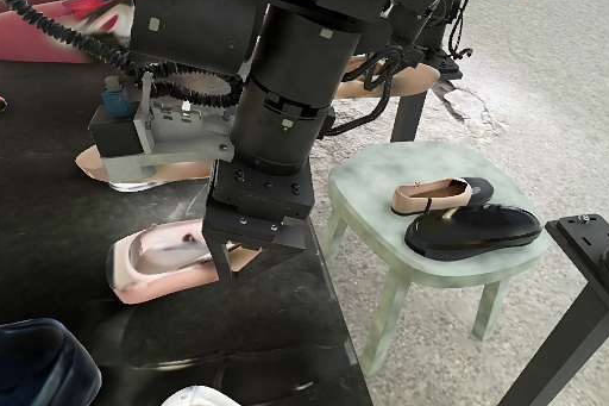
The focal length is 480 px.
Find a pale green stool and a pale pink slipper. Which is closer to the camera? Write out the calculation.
Pale green stool: at (357, 207), depth ≈ 87.6 cm
Pale pink slipper: at (139, 255), depth ≈ 54.4 cm
Comparison: 54.4 < 87.6
Closer to the camera: pale pink slipper
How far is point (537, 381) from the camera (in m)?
0.729
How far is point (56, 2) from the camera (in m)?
0.859
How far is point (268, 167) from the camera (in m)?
0.313
